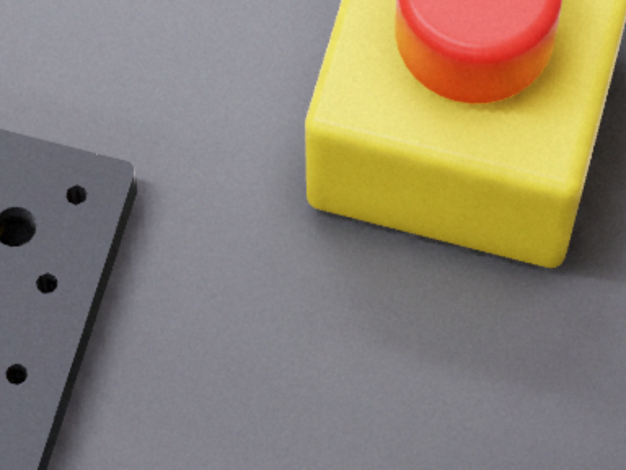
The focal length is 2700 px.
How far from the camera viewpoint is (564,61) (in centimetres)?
66.9

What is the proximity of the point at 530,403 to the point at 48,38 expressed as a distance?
0.165m

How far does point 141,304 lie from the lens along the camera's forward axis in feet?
2.314

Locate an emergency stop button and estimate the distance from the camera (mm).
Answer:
(437, 59), 645 mm

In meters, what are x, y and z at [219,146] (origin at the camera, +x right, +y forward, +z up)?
(-0.025, 0.722, 0.024)

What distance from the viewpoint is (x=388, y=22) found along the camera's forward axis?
2.209ft

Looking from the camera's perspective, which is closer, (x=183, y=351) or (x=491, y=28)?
(x=491, y=28)

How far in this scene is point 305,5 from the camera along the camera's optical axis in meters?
0.737

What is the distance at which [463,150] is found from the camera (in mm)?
661

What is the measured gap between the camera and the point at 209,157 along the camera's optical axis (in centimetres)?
72.1

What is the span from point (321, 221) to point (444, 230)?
1.35 inches

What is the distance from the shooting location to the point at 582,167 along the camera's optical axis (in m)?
0.661

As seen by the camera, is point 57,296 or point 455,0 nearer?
point 455,0

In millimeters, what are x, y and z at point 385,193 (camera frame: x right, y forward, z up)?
(18, 688, 11)

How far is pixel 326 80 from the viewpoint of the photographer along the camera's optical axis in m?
0.668

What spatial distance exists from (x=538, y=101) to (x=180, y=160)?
0.352 ft

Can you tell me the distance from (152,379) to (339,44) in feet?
0.331
